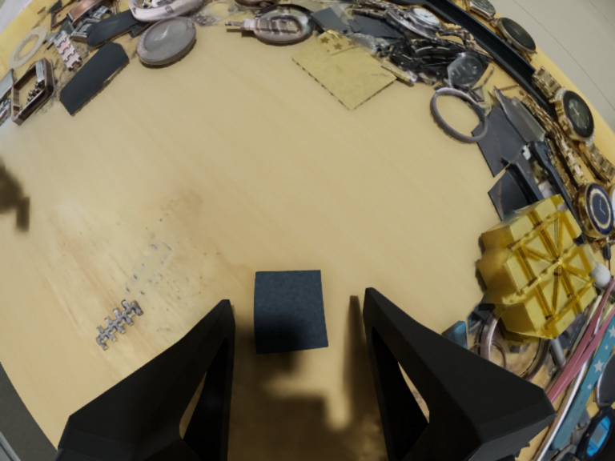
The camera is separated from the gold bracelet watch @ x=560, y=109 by 13.8 centimeters.
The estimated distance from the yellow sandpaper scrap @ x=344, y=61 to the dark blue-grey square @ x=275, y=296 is 12.6 centimeters.
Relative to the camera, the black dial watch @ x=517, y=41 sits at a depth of 15.7 centimeters.
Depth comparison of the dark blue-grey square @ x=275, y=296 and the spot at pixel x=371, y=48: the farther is the spot at pixel x=371, y=48.
